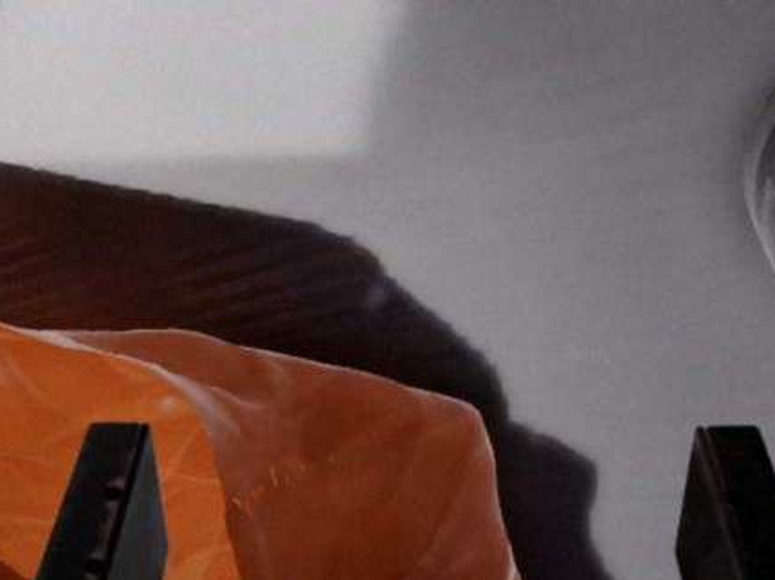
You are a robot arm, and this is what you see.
The gap from the gripper tips to the spot at pixel (x=9, y=244) is around 189mm.
